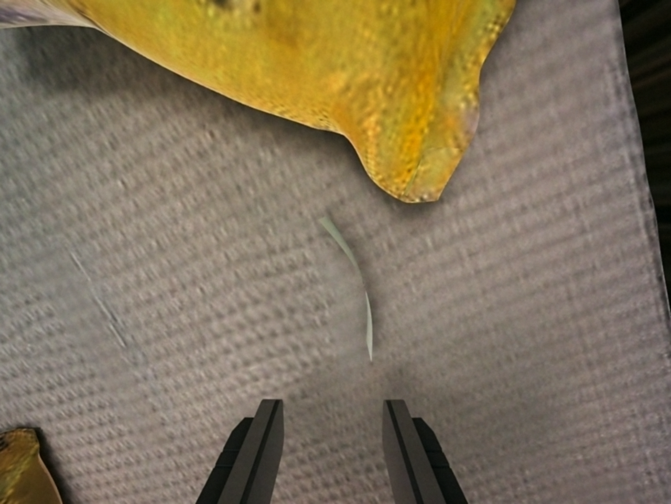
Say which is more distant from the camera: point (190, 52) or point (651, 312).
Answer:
Point (651, 312).
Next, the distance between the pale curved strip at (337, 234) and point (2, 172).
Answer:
180 mm.
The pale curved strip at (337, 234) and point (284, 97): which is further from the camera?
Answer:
The pale curved strip at (337, 234).
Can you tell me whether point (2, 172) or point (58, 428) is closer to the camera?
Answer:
Point (2, 172).
